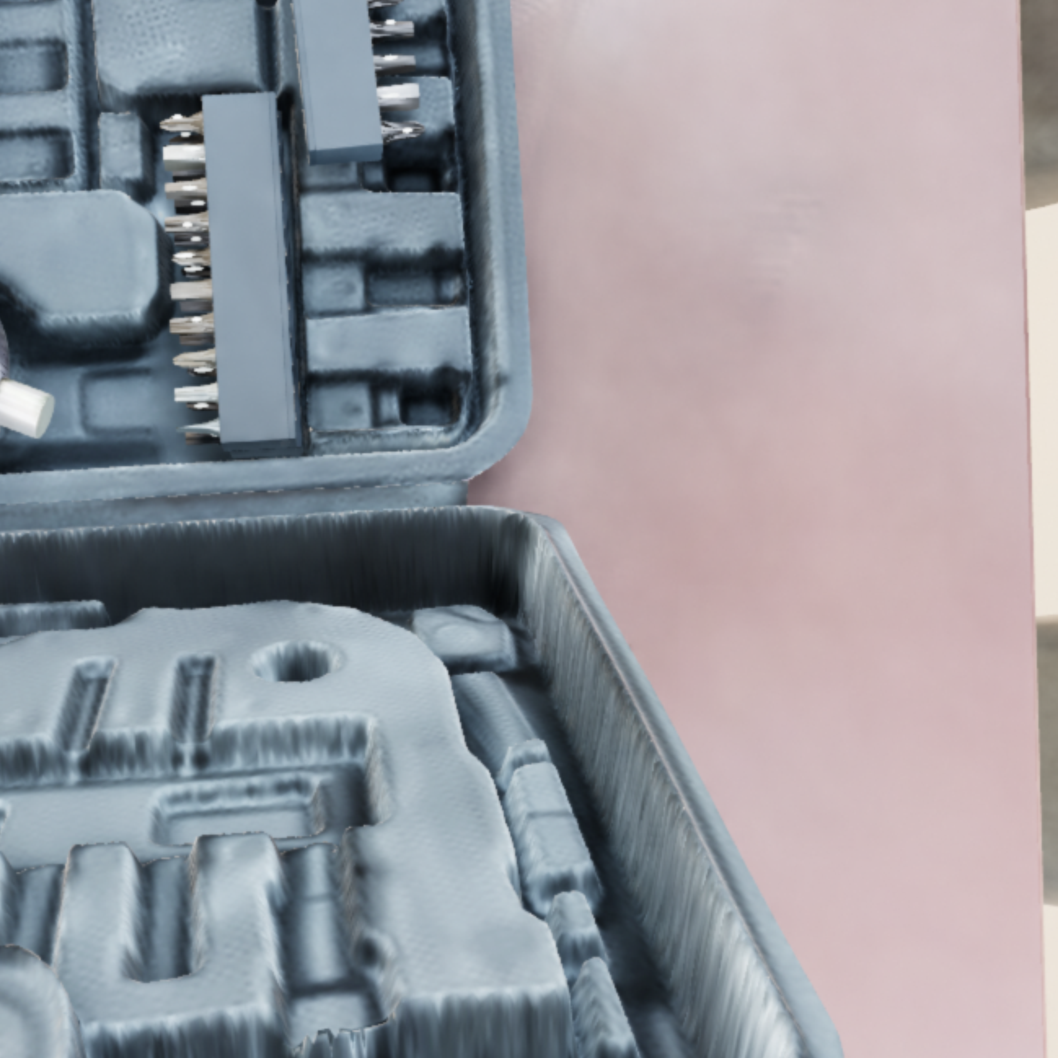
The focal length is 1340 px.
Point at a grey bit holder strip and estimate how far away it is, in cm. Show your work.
Position in the image: (237, 188)
Edges: (216, 94), (237, 449)
Apparent size = sqrt((237 - 216)**2 + (449 - 94)**2) = 356 px
Actual size ~ 8.3 cm
Depth = focal length * actual size / apparent size = 1340 * 8.3 / 356 = 31.2 cm
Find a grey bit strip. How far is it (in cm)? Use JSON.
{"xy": [341, 17], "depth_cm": 30.3}
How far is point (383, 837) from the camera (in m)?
0.191
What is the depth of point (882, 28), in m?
0.336
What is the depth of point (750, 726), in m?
0.319
